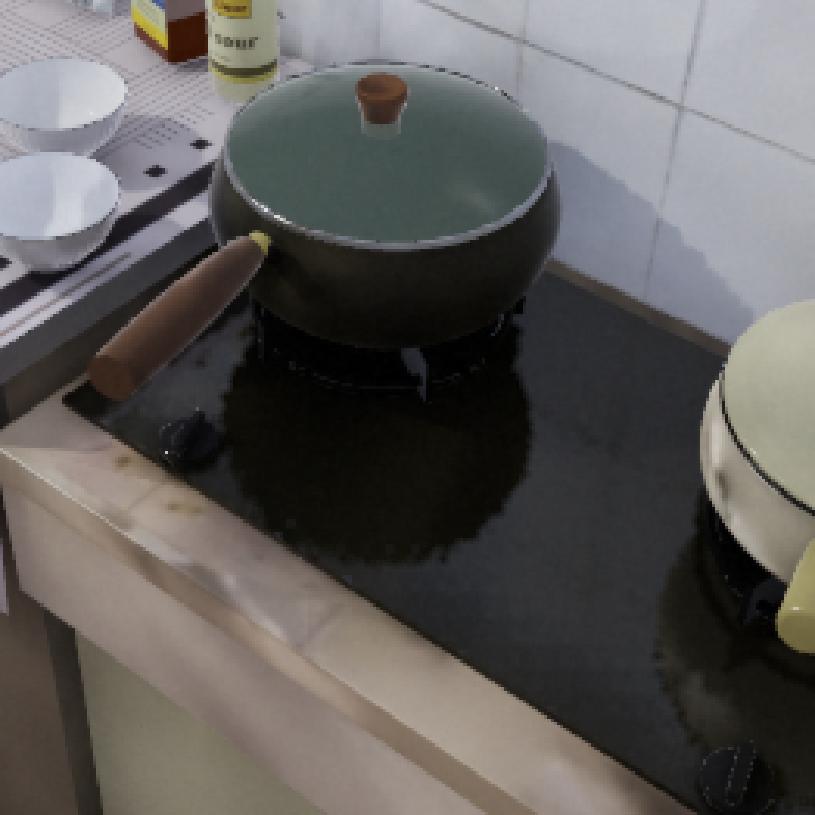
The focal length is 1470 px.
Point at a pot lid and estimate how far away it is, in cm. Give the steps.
Pixel: (480, 157)
Opposite edges: (223, 155), (550, 155)
Apparent size = 550 - 223 = 327 px
Physical size ≈ 24.8 cm
Distance = focal length * physical size / apparent size = 1470 * 24.8 / 327 = 111.5 cm
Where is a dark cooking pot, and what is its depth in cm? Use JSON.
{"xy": [362, 306], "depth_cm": 105.1}
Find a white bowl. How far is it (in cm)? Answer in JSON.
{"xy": [60, 222], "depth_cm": 117.0}
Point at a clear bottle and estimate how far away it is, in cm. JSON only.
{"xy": [250, 23], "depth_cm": 128.4}
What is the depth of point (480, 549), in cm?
104.7
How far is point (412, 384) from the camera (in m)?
1.14
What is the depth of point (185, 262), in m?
1.22
